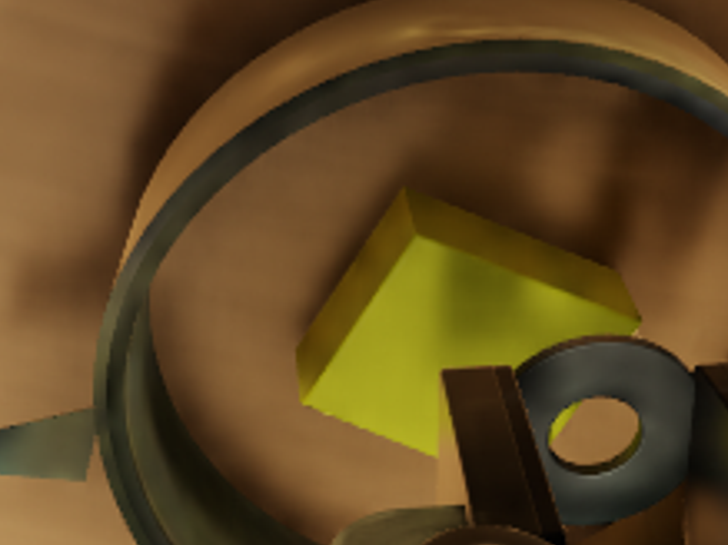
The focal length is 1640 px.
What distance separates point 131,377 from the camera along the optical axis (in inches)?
7.31

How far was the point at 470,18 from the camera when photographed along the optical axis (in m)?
0.173

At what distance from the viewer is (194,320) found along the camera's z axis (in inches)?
8.06

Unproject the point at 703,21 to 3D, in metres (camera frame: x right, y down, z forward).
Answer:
(0.039, -0.029, 0.193)

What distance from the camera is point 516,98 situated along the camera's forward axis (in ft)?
0.640

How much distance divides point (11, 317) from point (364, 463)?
0.050m

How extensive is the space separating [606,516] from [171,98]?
0.069 metres

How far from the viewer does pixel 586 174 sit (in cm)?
20.0

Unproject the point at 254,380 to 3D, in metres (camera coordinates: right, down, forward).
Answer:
(-0.014, 0.014, 0.209)

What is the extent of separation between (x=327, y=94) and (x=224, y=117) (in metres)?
0.016

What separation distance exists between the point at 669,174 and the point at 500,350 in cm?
3.1

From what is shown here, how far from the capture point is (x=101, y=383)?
0.179 m

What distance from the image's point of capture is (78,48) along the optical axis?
0.188 meters

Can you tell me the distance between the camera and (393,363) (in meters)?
0.192
